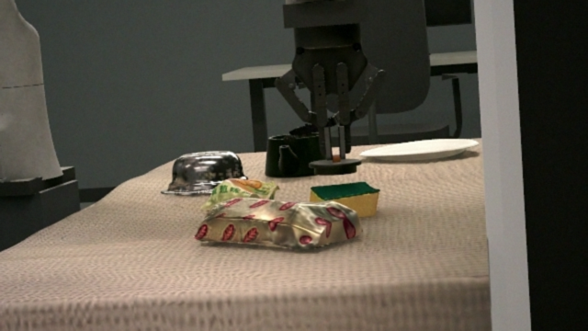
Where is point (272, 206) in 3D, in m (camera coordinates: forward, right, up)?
(1.298, -0.021, -0.040)

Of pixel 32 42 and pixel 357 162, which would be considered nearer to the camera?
pixel 357 162

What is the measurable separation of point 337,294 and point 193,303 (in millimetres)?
120

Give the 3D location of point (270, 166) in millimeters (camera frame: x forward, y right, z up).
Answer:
(1862, -33, -2)

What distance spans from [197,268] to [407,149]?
910mm

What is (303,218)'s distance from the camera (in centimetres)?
126.5

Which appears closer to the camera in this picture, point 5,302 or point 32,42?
point 5,302

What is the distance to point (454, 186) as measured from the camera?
1631 millimetres

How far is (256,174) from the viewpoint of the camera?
75.81 inches

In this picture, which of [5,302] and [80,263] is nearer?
[5,302]

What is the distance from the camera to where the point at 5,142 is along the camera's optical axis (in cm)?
192.4

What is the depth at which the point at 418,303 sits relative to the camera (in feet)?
3.50

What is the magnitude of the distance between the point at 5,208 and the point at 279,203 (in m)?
0.75

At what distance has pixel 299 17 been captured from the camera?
54.89 inches

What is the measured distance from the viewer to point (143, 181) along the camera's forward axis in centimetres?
188.5

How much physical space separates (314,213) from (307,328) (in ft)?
0.71

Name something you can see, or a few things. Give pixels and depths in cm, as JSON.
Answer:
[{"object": "kettle lid", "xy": [351, 168], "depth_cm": 146.7}, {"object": "white plate", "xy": [442, 147], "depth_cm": 204.5}, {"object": "silver foil package", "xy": [290, 218], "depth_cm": 126.7}]

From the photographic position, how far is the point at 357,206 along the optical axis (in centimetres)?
142.6
